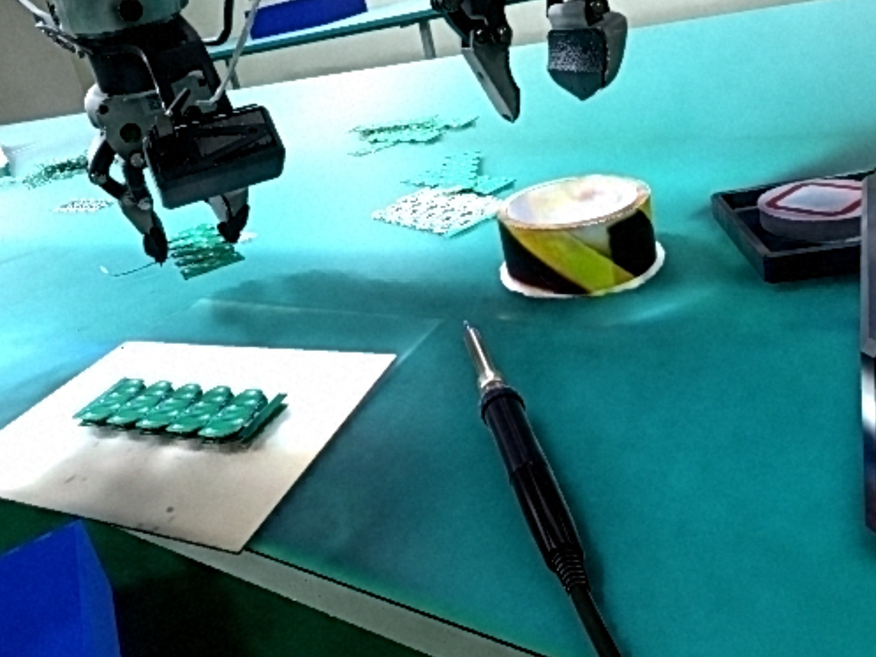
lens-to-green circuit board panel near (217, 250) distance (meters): 0.483
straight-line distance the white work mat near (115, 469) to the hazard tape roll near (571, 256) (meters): 0.255
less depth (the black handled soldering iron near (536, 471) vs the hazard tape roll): black handled soldering iron
